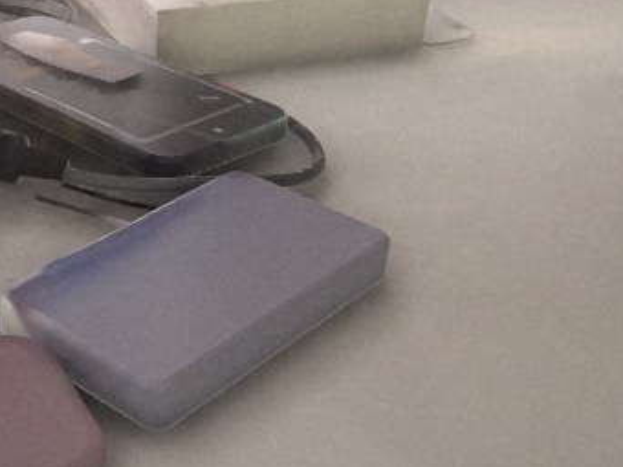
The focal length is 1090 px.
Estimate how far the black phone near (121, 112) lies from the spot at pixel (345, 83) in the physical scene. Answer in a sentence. As the crow flies, the spot at pixel (345, 83) to the black phone near (121, 112) is 98 millimetres.
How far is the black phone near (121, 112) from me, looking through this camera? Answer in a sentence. The range from the camera to the black phone near (121, 112) is 309 millimetres.
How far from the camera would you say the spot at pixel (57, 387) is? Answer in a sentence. The spot at pixel (57, 387) appears at a camera distance of 206 millimetres.
